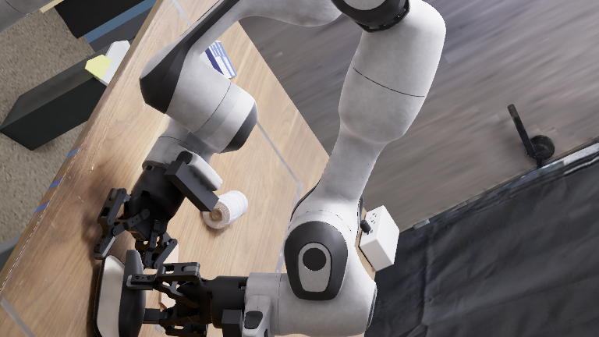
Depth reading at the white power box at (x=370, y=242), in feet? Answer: 10.5 feet
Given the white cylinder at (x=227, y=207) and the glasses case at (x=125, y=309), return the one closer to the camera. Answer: The glasses case
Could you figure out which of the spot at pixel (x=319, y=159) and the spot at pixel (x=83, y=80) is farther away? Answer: The spot at pixel (x=83, y=80)
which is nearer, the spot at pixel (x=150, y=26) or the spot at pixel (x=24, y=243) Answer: The spot at pixel (x=24, y=243)
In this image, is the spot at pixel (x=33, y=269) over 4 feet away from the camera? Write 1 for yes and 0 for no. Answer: 1
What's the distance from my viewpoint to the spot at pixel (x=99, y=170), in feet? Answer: 8.0 feet
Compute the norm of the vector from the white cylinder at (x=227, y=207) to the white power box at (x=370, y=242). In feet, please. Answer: 2.1 feet
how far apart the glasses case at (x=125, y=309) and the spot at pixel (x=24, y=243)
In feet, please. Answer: 0.5 feet
